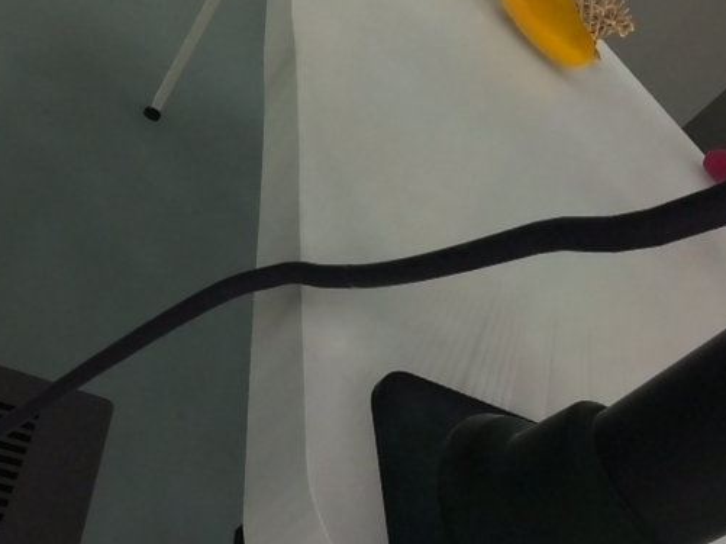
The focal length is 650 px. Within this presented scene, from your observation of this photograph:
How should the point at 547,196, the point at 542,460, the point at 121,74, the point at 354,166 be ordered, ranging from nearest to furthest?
the point at 542,460, the point at 354,166, the point at 547,196, the point at 121,74

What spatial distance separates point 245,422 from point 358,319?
980mm

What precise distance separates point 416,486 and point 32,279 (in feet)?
3.401

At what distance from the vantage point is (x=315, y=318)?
15.1 centimetres

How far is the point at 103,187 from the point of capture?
124.5 cm

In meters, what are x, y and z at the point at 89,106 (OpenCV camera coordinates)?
(-0.605, -0.365, 1.382)

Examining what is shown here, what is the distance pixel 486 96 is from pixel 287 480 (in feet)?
1.003

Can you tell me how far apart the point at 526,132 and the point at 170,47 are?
1.629m

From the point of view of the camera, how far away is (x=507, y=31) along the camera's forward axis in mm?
584

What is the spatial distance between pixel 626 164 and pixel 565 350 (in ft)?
1.049

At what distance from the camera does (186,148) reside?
1500mm

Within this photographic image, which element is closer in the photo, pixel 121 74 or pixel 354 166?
pixel 354 166

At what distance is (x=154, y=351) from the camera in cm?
106.8

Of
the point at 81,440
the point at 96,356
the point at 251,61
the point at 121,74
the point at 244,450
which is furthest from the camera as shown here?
the point at 251,61

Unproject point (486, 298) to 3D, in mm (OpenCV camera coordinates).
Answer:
(39, 8, 210)

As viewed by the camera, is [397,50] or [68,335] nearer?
[397,50]

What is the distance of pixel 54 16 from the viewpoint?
5.007 feet

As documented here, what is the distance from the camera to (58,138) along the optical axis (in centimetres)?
125.8

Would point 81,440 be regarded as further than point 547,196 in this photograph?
Yes

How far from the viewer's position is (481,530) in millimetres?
121

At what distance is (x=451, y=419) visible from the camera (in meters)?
0.148

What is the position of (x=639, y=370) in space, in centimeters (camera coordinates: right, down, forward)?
(10.2, 3.6, 24.6)

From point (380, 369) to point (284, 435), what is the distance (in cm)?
3.0
